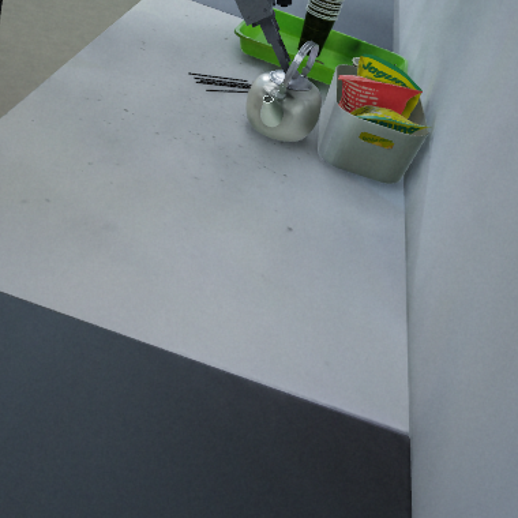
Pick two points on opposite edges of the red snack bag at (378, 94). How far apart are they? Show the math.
True size ~ 12.0 cm
Edge pixels: (342, 93), (414, 95)
Size in pixels = sqrt((414 - 342)**2 + (95 - 93)**2) = 72 px
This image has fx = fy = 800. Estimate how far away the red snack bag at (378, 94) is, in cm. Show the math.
Distance = focal length * true size / size in pixels = 800 * 12.0 / 72 = 133.3 cm
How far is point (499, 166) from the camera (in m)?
0.85
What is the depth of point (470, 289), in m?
0.80
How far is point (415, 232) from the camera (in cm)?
114.1
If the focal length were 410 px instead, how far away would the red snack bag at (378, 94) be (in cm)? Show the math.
Distance = focal length * true size / size in pixels = 410 * 12.0 / 72 = 68.3 cm
